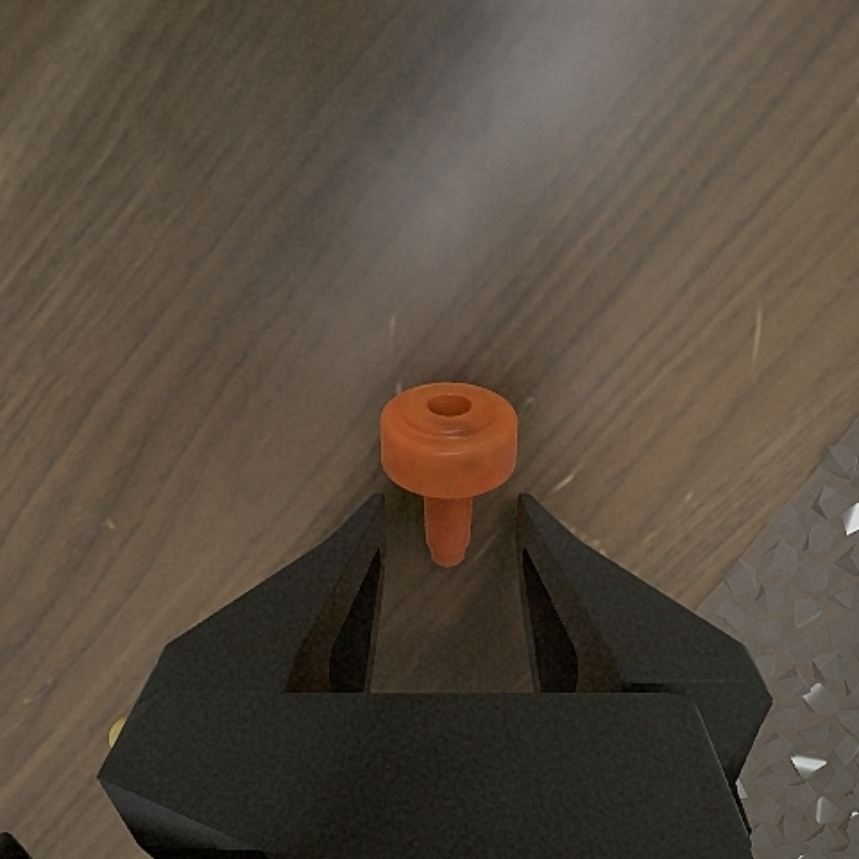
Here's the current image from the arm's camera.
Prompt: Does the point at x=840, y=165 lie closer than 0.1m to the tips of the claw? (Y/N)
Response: N.

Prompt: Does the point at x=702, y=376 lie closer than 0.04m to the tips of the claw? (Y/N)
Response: N.

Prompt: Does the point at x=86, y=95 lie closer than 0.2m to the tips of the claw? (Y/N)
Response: Y.

